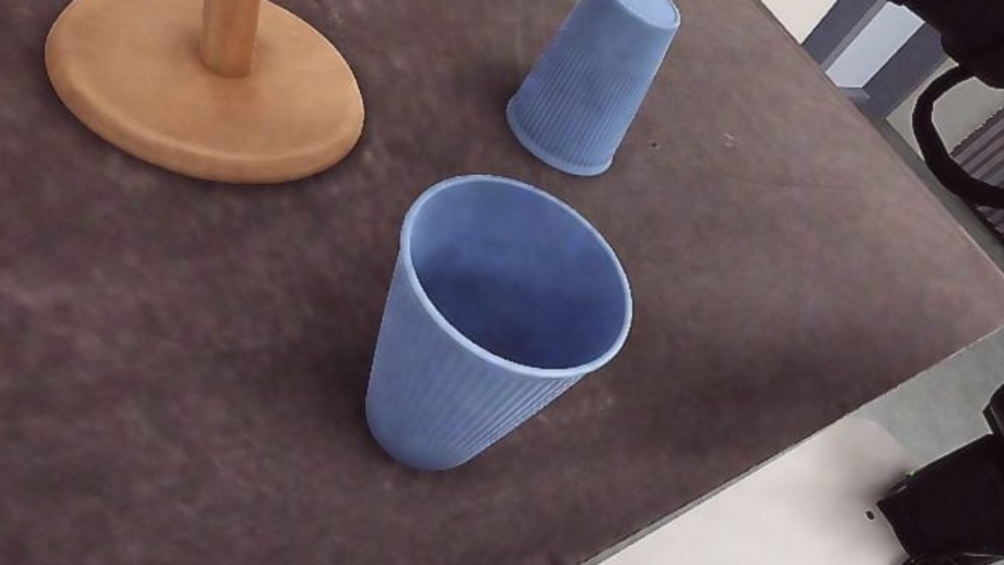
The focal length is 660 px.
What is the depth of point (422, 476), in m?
0.276
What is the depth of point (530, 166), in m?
0.427
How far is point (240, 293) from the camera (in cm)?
28.6
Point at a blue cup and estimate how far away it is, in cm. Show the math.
Position in the image: (486, 274)
Endpoints: (477, 453), (535, 186)
Apparent size = √((535 - 477)² + (453 - 186)²) = 273 px
Real size ≈ 10.3 cm
Distance = focal length × real size / apparent size = 660 × 10.3 / 273 = 24.9 cm
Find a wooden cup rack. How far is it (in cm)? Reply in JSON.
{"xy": [181, 86], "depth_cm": 31.9}
